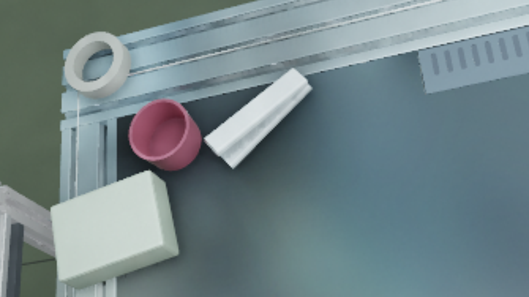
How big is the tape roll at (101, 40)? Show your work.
Actual span ≈ 6.3 cm
Edges: (74, 89), (120, 42)
Span in the image = √((120 − 74)² + (89 − 42)²) = 66 px
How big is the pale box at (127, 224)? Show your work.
Actual span ≈ 10.4 cm
Edges: (55, 250), (170, 210)
Span in the image = √((170 − 55)² + (250 − 210)²) = 122 px
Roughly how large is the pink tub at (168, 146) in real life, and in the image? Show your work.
Actual span ≈ 6.4 cm
Edges: (139, 110), (190, 161)
Span in the image = √((190 − 139)² + (161 − 110)²) = 72 px
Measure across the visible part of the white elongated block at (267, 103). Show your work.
Actual span ≈ 10.2 cm
Edges: (217, 154), (299, 72)
Span in the image = √((299 − 217)² + (154 − 72)²) = 116 px
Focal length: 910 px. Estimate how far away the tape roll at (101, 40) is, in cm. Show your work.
Depth = focal length × actual span / span in the image = 910 × 6.3 / 66 = 86.9 cm
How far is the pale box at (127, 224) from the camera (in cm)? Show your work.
Depth = focal length × actual span / span in the image = 910 × 10.4 / 122 = 77.6 cm
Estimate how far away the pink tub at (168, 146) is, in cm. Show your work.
Depth = focal length × actual span / span in the image = 910 × 6.4 / 72 = 80.9 cm
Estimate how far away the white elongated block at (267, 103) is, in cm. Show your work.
Depth = focal length × actual span / span in the image = 910 × 10.2 / 116 = 80.0 cm
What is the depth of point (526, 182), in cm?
68.5
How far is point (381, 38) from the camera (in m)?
0.788
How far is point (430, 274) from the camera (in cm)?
68.2
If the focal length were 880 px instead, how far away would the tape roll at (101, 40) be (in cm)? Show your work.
Depth = focal length × actual span / span in the image = 880 × 6.3 / 66 = 84.0 cm
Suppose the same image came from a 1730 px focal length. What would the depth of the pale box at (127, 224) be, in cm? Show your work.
Depth = focal length × actual span / span in the image = 1730 × 10.4 / 122 = 147.5 cm
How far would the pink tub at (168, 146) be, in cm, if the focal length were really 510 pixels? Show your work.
Depth = focal length × actual span / span in the image = 510 × 6.4 / 72 = 45.3 cm
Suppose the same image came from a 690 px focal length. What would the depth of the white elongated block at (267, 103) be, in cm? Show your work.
Depth = focal length × actual span / span in the image = 690 × 10.2 / 116 = 60.7 cm
